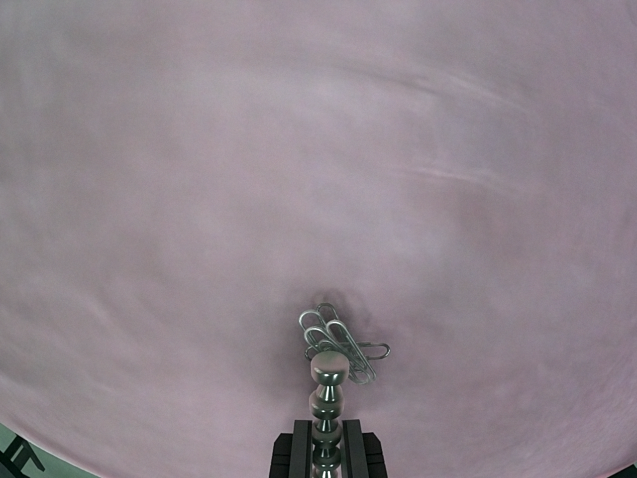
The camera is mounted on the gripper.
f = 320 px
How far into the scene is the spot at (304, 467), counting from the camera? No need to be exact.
around 3 inches
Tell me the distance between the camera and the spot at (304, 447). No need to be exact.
around 4 inches
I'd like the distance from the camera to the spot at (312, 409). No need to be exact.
around 4 inches
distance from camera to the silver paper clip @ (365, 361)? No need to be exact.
around 4 inches
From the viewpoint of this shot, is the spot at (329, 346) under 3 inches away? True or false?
false
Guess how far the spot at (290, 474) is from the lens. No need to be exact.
around 3 inches
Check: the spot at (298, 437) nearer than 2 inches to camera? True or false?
false
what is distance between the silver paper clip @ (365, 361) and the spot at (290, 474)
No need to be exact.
around 2 inches
